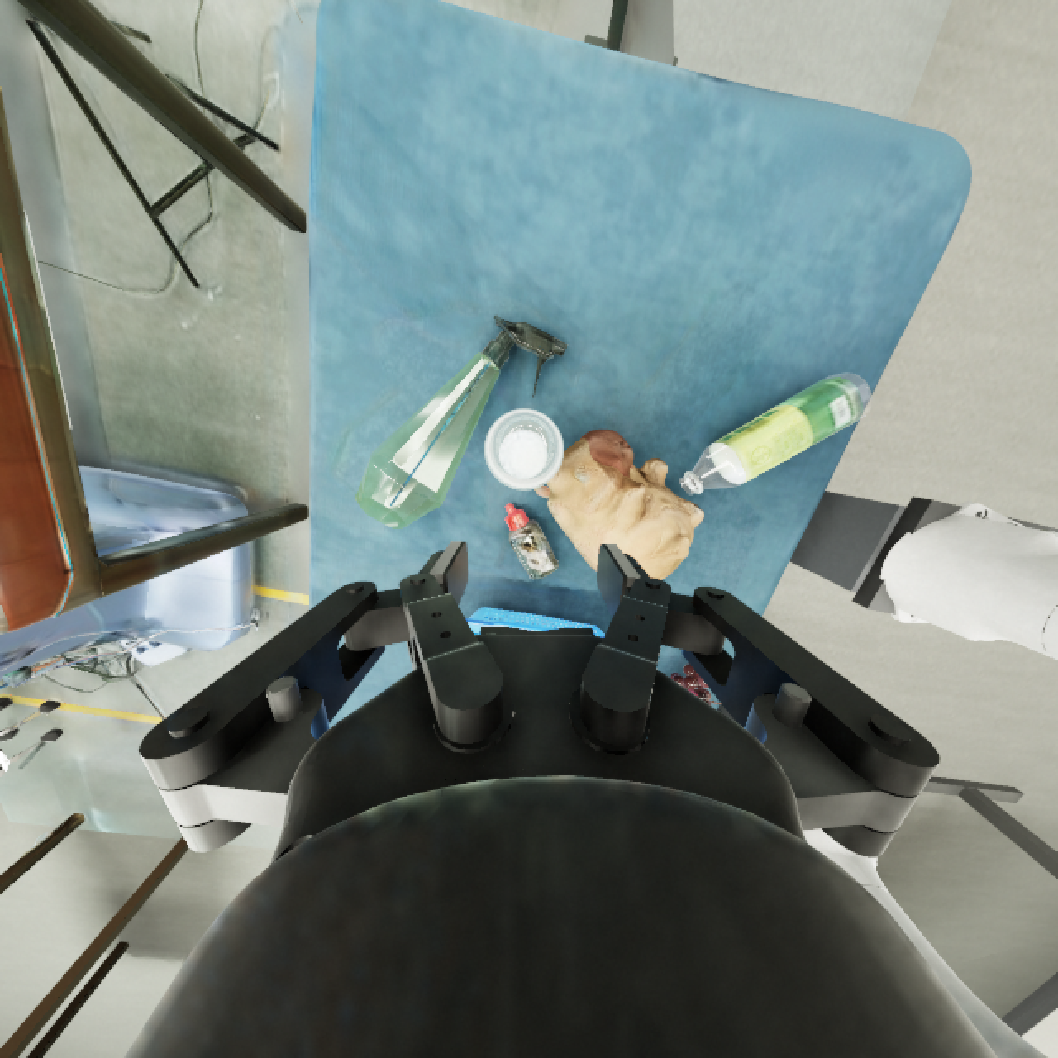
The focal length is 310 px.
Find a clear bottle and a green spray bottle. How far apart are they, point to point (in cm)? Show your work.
Clear bottle: at (789, 433), depth: about 35.8 cm
Green spray bottle: at (394, 490), depth: about 35.4 cm
Gap across the image: about 45.6 cm
Depth gap = 35.8 - 35.4 = 0.4 cm
Distance = sqrt(gap across the image^2 + depth gap^2) = sqrt(45.6^2 + 0.4^2) = 45.6 cm
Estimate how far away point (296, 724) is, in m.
0.06
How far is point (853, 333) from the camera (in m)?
0.38
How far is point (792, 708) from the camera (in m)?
0.06
